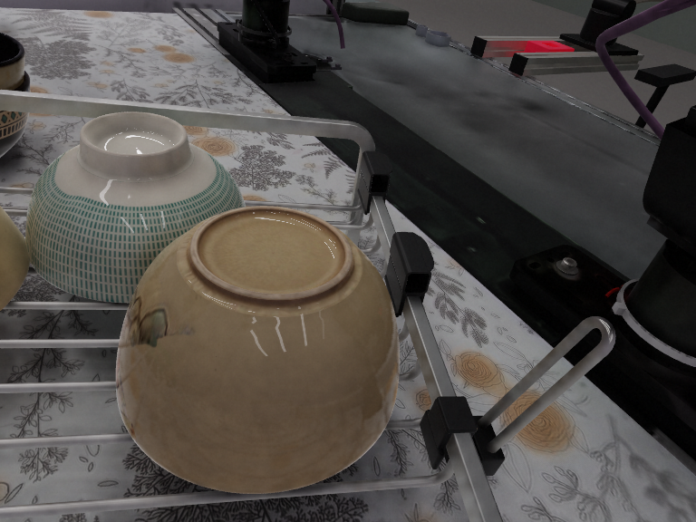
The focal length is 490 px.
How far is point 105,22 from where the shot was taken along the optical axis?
2.362ft

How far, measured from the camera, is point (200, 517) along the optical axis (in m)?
0.201

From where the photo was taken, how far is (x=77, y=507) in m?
0.156

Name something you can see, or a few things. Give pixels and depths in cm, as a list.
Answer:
- silver wire dish rack (479, 441): 18.6 cm
- tan bowl (309, 333): 15.3 cm
- dark rectangular block (369, 15): 99.2 cm

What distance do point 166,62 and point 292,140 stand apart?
0.252 m

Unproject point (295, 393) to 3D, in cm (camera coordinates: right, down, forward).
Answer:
(-1.6, 4.1, 15.1)

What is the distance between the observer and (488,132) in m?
0.615

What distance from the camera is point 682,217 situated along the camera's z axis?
0.779 ft

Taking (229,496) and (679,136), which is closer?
(229,496)

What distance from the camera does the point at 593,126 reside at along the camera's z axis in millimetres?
698

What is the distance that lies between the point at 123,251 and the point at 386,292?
4.68 inches

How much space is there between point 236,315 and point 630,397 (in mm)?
262

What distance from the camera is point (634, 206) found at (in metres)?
0.511

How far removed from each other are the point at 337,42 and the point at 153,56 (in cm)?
34.0

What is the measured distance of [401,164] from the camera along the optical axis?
0.498 m

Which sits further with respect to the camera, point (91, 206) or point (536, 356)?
point (536, 356)

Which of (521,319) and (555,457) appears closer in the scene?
(555,457)

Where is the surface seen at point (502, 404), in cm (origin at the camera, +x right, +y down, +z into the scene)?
(5.8, 5.4, 18.3)
